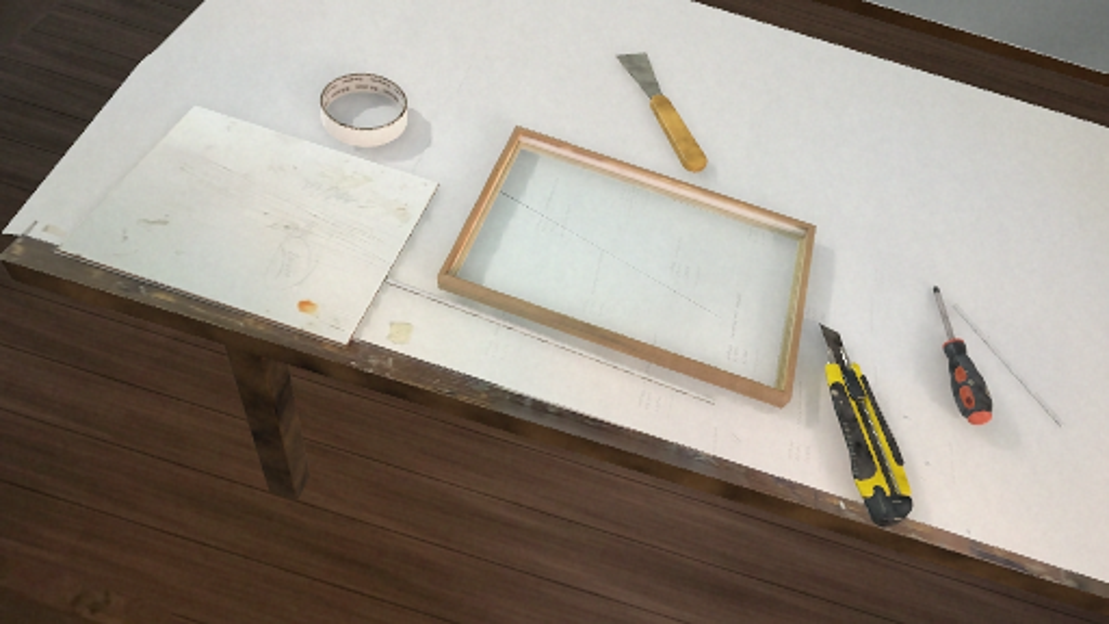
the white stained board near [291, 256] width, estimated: 25.4 cm
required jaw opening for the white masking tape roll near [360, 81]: 8.6 cm
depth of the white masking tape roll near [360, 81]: 83.4 cm
